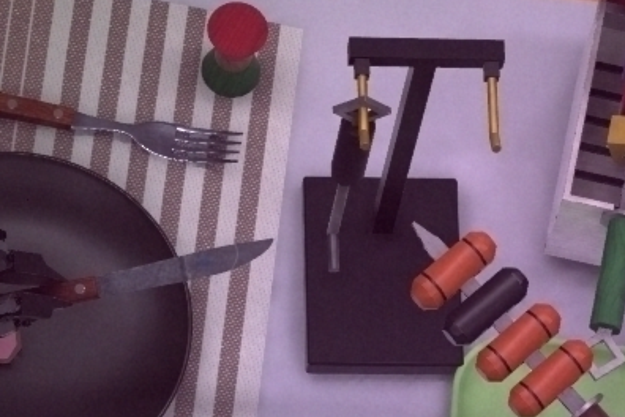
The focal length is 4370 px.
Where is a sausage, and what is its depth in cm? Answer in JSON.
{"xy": [531, 332], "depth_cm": 240.9}
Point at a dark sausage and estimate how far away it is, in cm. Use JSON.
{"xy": [472, 318], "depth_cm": 240.7}
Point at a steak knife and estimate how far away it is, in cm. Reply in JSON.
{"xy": [103, 286], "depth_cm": 241.6}
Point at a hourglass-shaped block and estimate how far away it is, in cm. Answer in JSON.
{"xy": [234, 79], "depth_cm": 259.2}
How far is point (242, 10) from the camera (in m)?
2.563
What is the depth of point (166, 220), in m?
2.571
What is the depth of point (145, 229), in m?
2.545
